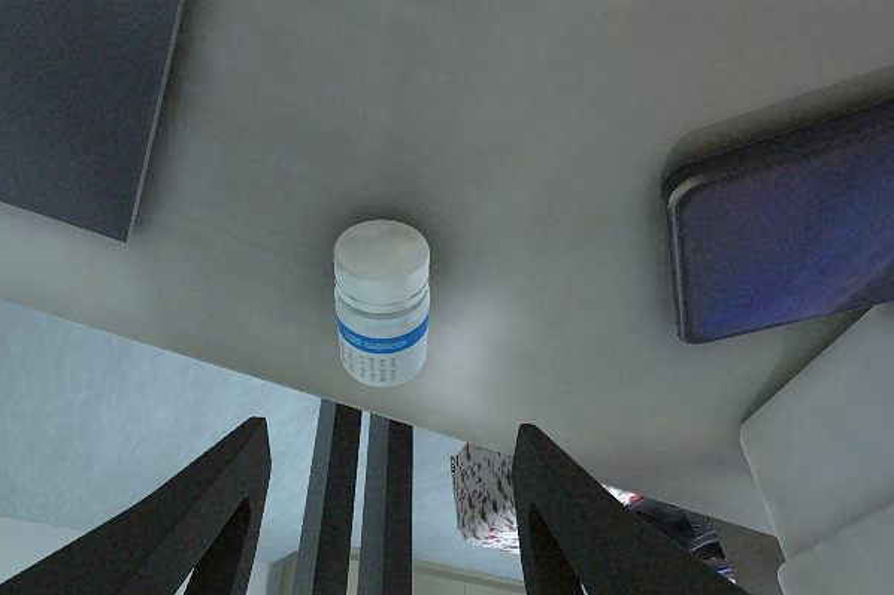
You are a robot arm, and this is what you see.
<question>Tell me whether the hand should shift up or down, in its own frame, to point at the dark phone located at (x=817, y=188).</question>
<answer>Up.</answer>
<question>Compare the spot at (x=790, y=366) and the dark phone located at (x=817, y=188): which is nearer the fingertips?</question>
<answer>The dark phone located at (x=817, y=188).</answer>
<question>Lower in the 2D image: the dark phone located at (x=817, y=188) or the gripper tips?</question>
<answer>The gripper tips.</answer>
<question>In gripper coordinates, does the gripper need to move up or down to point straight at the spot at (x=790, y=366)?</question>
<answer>Down.</answer>
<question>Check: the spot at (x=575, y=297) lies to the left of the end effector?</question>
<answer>No.</answer>
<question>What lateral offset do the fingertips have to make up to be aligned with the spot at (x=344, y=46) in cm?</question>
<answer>Left 1.2 cm.</answer>
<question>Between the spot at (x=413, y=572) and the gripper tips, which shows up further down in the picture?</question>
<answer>The spot at (x=413, y=572).</answer>
